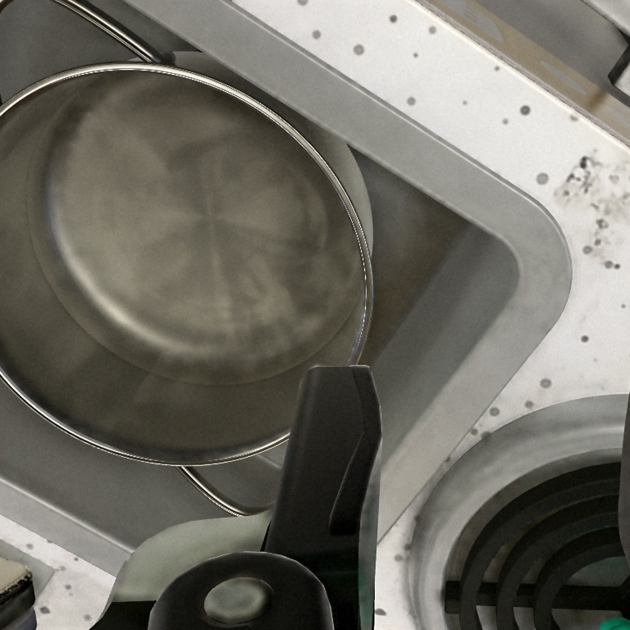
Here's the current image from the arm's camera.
You're trying to reach the spot at <165, 76>. Move left or right?

left

Check the distance from my fingertips to the spot at <61, 537>. Measure in cm.

25.8

Can you tell how far the spot at <165, 76> is from the camera, in cm?

33.0

